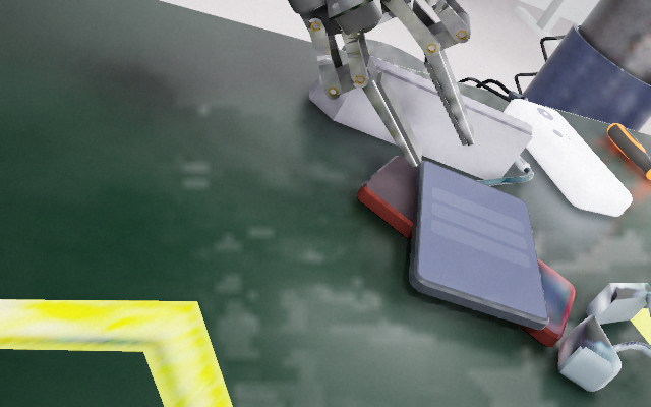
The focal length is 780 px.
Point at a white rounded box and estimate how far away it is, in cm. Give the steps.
Location: (569, 172)
Edge pixels: (513, 99), (616, 216)
Size in pixels = √((616 - 513)² + (216 - 99)²) = 156 px
Actual size ≈ 15.8 cm
Depth = focal length × actual size / size in pixels = 780 × 15.8 / 156 = 79.0 cm
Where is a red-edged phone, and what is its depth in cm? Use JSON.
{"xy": [388, 192], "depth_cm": 54.8}
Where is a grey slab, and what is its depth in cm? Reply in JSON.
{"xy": [498, 115], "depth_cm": 63.9}
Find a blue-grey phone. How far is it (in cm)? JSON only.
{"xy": [479, 268], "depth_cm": 50.9}
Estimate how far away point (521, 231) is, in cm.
58.1
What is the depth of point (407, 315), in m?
0.47
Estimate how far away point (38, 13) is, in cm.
53.1
